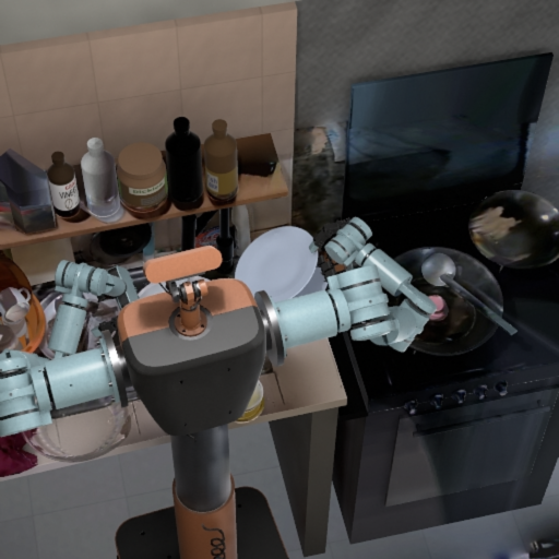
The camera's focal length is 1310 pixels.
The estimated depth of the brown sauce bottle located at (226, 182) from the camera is 3.16 m.
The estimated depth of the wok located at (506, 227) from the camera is 3.66 m.
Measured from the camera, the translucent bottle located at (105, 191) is 3.10 m away.
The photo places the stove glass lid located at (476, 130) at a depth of 3.52 m.
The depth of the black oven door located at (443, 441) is 3.70 m.
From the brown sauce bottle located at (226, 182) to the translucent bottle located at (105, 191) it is 0.29 m.
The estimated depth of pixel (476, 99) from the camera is 3.42 m.
